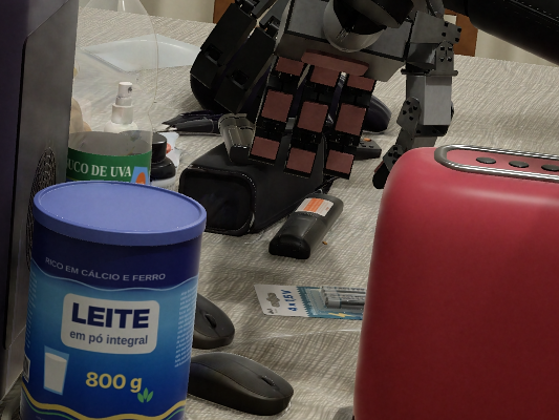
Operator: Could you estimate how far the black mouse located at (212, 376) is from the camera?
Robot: About 1.95 metres
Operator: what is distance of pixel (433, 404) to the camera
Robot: About 1.82 metres
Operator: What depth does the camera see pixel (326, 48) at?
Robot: About 2.08 metres
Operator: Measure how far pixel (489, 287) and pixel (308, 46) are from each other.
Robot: About 0.39 metres
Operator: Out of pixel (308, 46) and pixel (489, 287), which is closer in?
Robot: Pixel (489, 287)
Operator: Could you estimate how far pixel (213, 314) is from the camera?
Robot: About 2.10 metres
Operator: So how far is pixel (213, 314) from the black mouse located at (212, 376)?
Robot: About 0.15 metres
